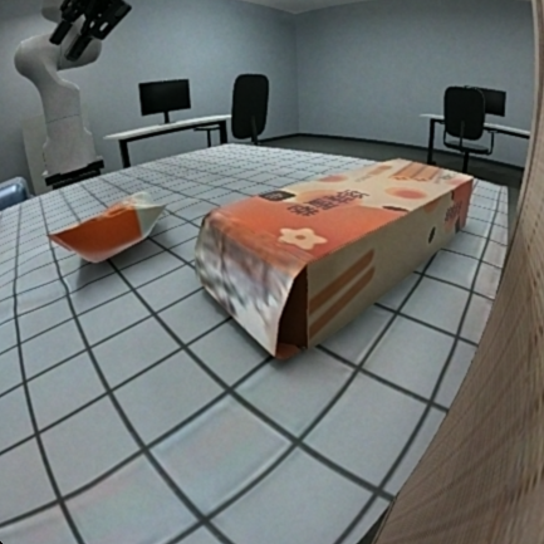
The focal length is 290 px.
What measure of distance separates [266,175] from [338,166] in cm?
12.7

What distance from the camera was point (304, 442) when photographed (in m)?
0.100

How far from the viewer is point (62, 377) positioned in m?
0.124

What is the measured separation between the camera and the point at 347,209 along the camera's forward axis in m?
0.156

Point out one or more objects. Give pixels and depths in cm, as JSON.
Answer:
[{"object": "orange snack box", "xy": [403, 210], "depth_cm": 15.1}]

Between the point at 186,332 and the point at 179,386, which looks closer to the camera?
the point at 179,386

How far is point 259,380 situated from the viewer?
0.129 m

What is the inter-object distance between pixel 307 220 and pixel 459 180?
0.514 feet

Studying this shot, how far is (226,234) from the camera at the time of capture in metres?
0.148

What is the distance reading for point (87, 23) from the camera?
0.216 meters

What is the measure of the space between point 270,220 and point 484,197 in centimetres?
32.1

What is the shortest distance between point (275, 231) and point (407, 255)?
89mm

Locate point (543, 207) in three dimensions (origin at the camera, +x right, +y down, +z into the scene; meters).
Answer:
(0.292, -0.058, 0.213)

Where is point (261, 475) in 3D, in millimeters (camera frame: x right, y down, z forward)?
(-5, 75, 90)

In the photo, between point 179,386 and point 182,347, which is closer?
point 179,386

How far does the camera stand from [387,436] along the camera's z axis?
9.7 centimetres

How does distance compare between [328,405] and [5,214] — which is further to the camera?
[5,214]

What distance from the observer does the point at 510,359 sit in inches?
9.17
